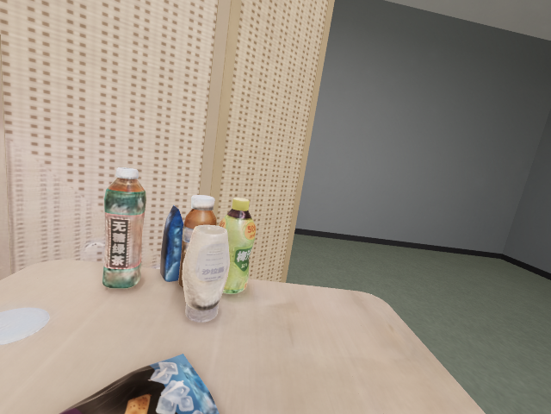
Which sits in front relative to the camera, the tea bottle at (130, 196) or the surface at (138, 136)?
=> The tea bottle at (130, 196).
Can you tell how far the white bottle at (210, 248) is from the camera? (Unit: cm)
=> 37.8 centimetres.
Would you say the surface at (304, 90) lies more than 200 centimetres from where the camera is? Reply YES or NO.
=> NO.
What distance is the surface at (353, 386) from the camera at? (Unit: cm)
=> 32.8 centimetres.
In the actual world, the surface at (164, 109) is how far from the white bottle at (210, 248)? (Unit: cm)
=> 49.3 centimetres.
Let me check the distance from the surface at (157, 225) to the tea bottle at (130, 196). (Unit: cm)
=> 36.0 centimetres.
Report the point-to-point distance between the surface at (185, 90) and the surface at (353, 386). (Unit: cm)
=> 74.3 centimetres.
